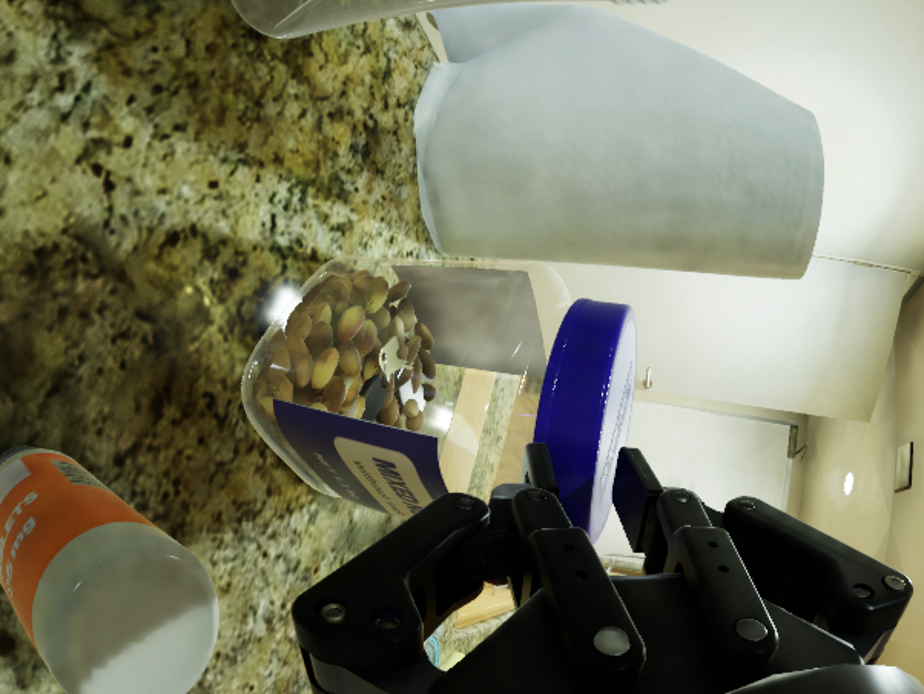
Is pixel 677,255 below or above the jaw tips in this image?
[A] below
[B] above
B
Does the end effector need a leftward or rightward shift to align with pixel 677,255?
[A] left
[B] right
B
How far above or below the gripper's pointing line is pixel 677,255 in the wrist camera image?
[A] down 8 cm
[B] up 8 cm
B
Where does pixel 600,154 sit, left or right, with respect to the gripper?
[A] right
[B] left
A
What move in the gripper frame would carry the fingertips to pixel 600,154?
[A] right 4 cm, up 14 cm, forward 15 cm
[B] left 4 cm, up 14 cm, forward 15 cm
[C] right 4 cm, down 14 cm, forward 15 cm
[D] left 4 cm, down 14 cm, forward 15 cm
A
